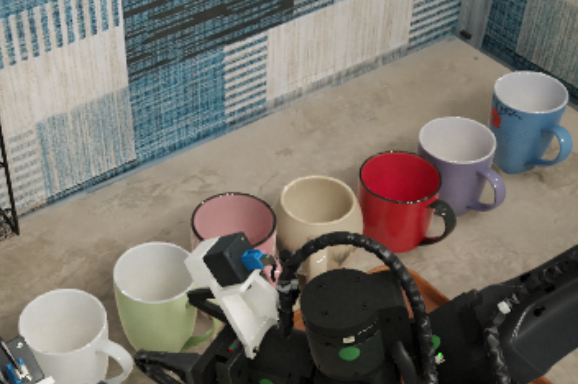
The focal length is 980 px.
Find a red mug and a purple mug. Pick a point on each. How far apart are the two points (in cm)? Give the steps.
Red mug: at (383, 182), depth ≈ 114.0 cm
Purple mug: at (463, 156), depth ≈ 117.8 cm
Difference in the image plane ≈ 11.1 cm
Depth difference = 117.8 - 114.0 = 3.8 cm
Total distance = sqrt(difference in the image plane^2 + depth difference^2) = sqrt(11.1^2 + 3.8^2) = 11.7 cm
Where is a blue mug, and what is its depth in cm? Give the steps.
Pixel: (518, 146)
Edges: (524, 70), (533, 168)
Size in the image = sqrt((533 - 524)^2 + (168 - 70)^2) = 98 px
Actual size ≈ 11.8 cm
Distance = focal length * actual size / size in the image = 980 * 11.8 / 98 = 118.0 cm
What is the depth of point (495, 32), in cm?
144.0
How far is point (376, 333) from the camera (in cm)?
68.0
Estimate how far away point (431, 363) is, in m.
0.679
